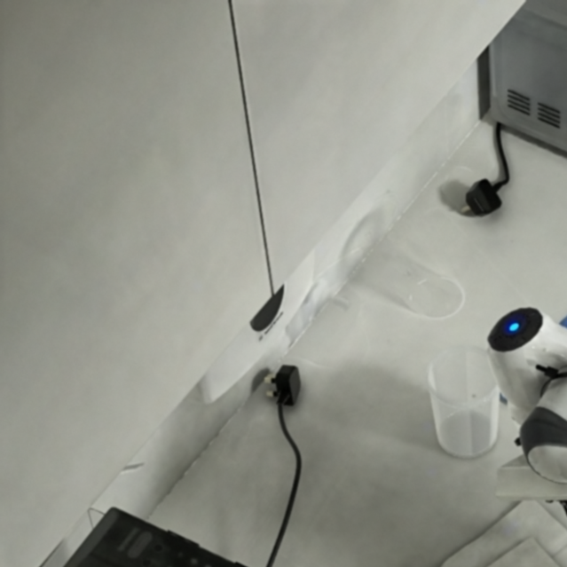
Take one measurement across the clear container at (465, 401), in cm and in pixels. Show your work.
True size ≈ 15.3 cm
Endpoints: (453, 346), (478, 455)
Size in the image = √((478 − 453)² + (455 − 346)²) = 112 px
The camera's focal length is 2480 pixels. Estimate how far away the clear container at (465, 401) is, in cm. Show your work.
Depth = focal length × true size ÷ size in the image = 2480 × 15.3 ÷ 112 = 338.8 cm
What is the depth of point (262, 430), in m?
3.296
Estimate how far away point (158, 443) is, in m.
3.149
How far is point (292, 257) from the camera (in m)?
2.603
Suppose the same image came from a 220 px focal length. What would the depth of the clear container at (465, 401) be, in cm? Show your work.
Depth = focal length × true size ÷ size in the image = 220 × 15.3 ÷ 112 = 30.1 cm
